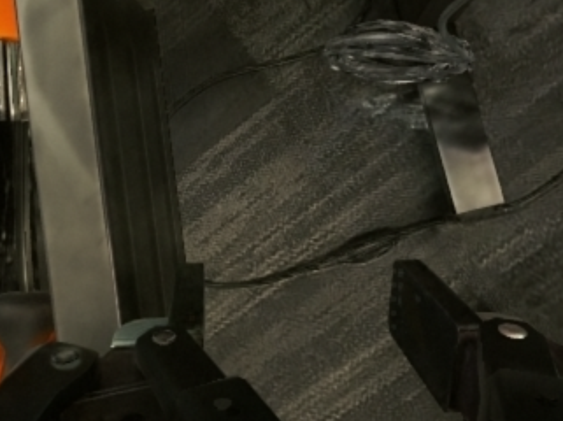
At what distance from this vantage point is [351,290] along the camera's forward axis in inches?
37.11

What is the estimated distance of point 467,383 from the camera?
127 millimetres

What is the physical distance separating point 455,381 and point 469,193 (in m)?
0.776

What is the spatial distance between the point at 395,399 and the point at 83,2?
907 mm

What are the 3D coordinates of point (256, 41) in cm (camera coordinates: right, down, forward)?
(-4.3, -27.1, 94.1)

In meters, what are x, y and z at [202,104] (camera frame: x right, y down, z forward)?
(-0.131, -0.173, 0.947)

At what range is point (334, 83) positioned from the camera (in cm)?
93.6

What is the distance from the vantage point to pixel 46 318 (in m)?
0.169

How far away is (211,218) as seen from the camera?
95.1cm

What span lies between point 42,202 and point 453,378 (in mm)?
98

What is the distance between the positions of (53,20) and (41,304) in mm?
84

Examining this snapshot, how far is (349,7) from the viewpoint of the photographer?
0.932m

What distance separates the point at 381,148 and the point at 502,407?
86.1 cm

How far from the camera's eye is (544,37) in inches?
36.22

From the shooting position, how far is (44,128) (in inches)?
5.11

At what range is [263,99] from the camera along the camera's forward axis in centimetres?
94.2

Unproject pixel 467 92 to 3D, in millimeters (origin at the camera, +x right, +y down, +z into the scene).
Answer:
(256, -167, 870)
